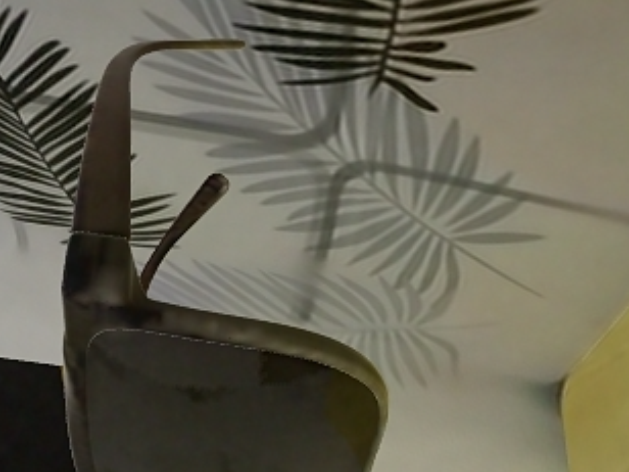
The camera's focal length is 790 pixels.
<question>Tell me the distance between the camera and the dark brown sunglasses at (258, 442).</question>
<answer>12.3 centimetres</answer>
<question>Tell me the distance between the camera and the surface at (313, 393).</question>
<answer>11.6 centimetres</answer>
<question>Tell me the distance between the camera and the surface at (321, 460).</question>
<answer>12.9 centimetres</answer>
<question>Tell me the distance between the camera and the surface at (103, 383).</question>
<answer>11.3 centimetres</answer>
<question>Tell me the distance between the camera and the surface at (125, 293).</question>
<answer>10.1 centimetres</answer>
